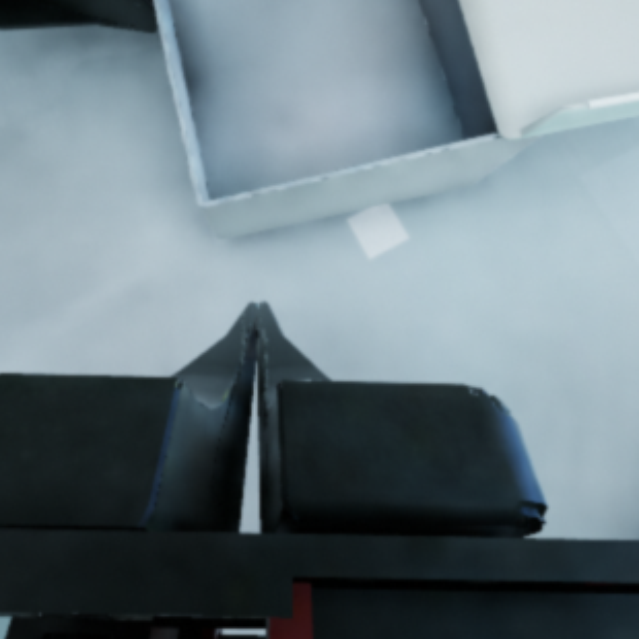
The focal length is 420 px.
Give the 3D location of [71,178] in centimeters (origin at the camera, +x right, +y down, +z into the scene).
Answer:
(-12.5, -7.2, 19.0)

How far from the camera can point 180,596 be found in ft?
0.096

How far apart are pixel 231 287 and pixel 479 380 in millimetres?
124

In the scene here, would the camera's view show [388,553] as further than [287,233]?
No

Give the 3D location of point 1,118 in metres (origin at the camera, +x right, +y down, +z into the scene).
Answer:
(-0.164, -0.104, 0.185)

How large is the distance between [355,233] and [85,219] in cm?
13.4

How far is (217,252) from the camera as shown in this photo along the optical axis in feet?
0.654

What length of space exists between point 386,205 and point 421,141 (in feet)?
0.121

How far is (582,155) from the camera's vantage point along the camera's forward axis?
224 mm

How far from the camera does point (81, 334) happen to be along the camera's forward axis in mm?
191

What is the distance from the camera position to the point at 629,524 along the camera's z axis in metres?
0.222

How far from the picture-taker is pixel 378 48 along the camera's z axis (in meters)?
0.205

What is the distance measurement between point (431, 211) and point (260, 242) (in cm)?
8.7

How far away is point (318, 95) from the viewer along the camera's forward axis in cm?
20.0

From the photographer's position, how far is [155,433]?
0.114 feet

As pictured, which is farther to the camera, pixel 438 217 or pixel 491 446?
pixel 438 217

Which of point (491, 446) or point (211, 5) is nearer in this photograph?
point (491, 446)

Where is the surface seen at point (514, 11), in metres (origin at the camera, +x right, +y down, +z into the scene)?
(0.070, -0.114, 0.144)

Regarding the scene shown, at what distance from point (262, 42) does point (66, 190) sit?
0.126m

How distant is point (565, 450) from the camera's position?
8.63 inches
